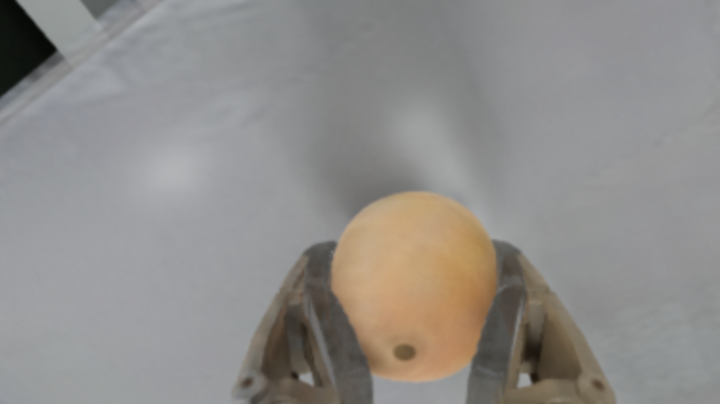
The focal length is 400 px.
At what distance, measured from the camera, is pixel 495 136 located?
175 millimetres

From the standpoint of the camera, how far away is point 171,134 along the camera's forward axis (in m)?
0.200

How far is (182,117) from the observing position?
0.195m

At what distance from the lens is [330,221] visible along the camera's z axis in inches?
8.26

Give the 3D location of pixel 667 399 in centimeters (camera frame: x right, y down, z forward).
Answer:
(18.5, 11.8, 23.3)

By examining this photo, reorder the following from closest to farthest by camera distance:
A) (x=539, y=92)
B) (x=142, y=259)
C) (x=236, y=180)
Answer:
(x=539, y=92), (x=236, y=180), (x=142, y=259)

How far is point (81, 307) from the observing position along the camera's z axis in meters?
0.265

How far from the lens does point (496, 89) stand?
165 millimetres

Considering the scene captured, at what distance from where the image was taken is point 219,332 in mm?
259

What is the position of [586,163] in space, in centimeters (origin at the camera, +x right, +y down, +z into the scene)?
(10.5, -1.8, 17.4)

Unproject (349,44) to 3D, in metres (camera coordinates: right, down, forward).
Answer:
(-0.004, -0.068, 0.167)

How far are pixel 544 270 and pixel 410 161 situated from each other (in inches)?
3.66

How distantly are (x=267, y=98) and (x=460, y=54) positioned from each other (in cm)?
8.9

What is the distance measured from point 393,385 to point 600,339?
12.6 cm

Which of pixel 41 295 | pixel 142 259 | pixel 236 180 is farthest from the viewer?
pixel 41 295

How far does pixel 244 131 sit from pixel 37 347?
22.4 centimetres

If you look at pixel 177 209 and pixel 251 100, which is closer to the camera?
pixel 251 100

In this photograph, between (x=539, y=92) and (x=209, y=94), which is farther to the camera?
(x=209, y=94)

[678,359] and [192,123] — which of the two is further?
[678,359]

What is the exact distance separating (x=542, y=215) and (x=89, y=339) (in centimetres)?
28.9

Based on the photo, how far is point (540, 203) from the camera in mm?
187

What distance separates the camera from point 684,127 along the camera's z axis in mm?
160

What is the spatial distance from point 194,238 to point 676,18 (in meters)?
0.249
